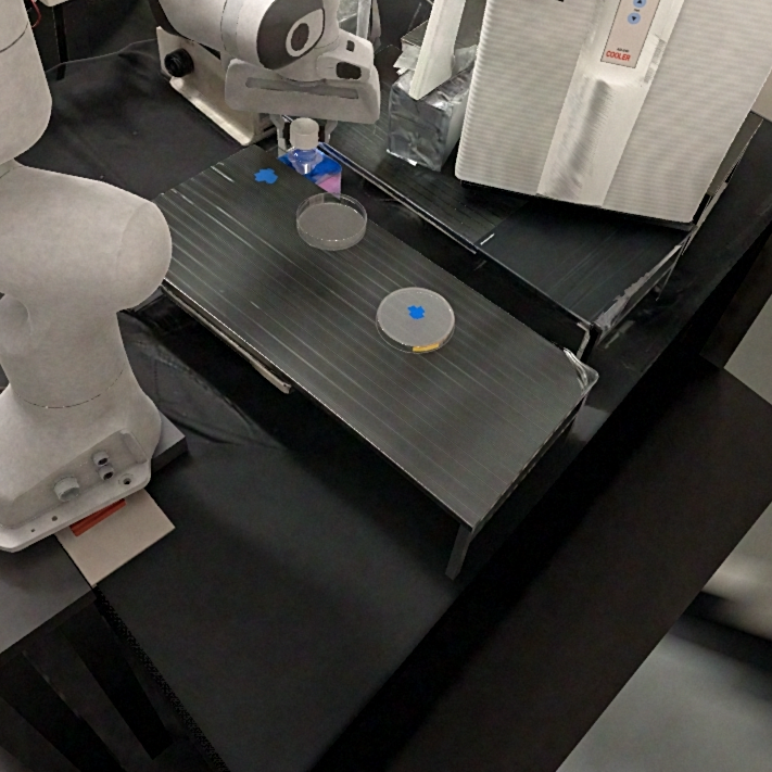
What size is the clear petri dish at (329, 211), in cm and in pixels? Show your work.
Actual size ≈ 9.1 cm
Edge pixels: (296, 221), (366, 221)
Size in pixels = 366 − 296 = 70 px
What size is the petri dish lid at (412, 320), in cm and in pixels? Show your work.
Actual size ≈ 9.4 cm
Edge pixels: (375, 320), (454, 320)
Size in pixels = 454 − 375 = 79 px
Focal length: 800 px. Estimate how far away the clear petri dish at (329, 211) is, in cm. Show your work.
Distance from the camera = focal length × actual size ÷ size in pixels = 800 × 9.1 ÷ 70 = 104.0 cm
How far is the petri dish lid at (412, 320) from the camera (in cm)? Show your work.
Distance from the camera = focal length × actual size ÷ size in pixels = 800 × 9.4 ÷ 79 = 95.2 cm
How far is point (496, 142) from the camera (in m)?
1.03
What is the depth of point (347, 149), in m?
1.15
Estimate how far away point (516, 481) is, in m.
0.91
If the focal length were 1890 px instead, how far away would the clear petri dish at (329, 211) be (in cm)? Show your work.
Distance from the camera = focal length × actual size ÷ size in pixels = 1890 × 9.1 ÷ 70 = 245.7 cm
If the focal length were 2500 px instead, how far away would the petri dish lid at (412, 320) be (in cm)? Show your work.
Distance from the camera = focal length × actual size ÷ size in pixels = 2500 × 9.4 ÷ 79 = 297.5 cm
